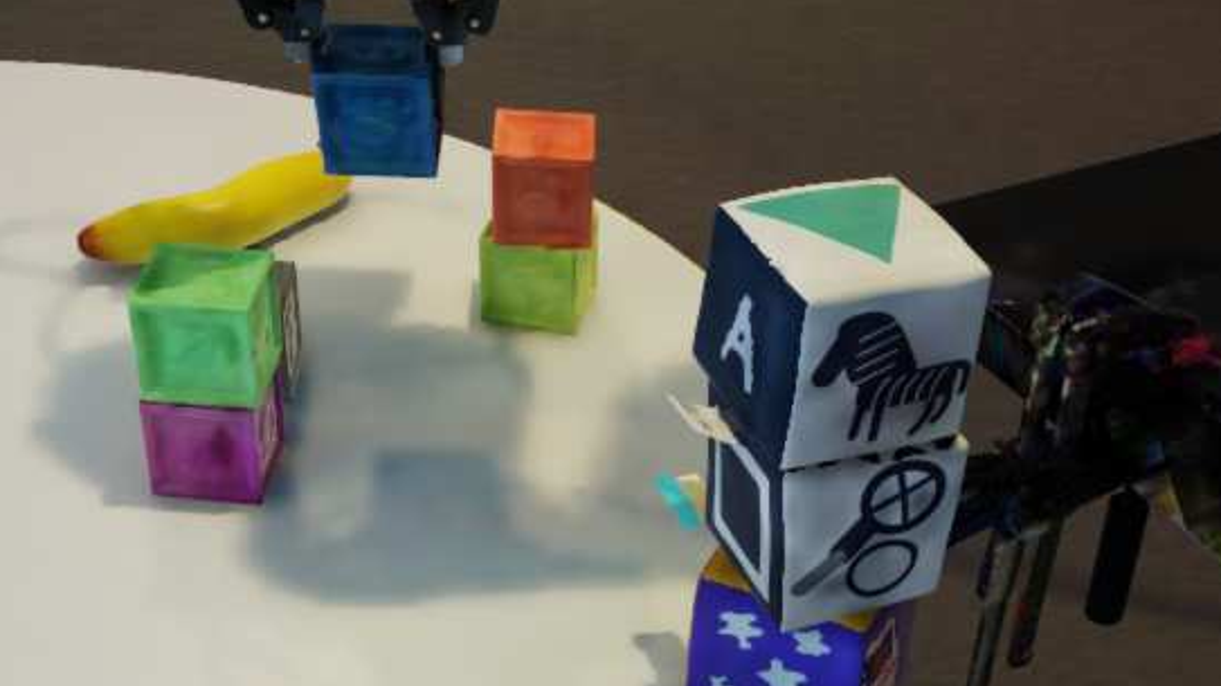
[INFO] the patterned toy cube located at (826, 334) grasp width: 11cm
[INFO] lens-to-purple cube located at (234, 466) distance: 90cm
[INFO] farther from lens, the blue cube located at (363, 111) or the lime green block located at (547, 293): the lime green block
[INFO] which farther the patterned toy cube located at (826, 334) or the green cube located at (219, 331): the green cube
